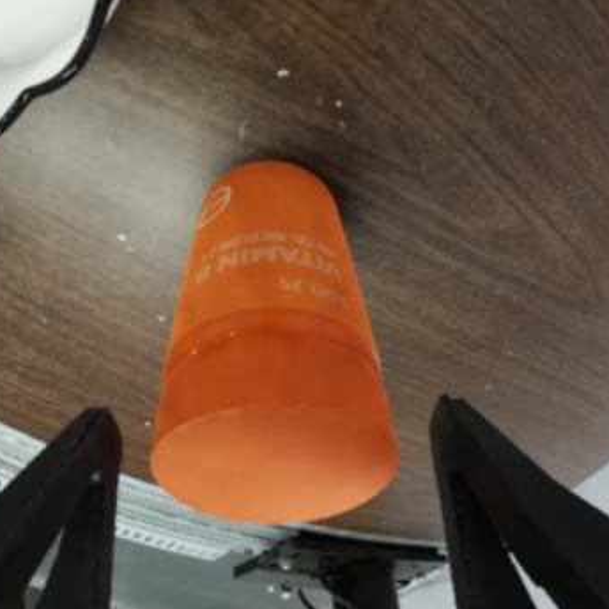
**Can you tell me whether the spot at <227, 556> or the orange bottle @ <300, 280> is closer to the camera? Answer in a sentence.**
The orange bottle @ <300, 280> is nearer the lens.

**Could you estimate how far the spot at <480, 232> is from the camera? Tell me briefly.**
7.2 in or so.

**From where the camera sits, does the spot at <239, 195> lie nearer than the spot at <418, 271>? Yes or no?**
yes

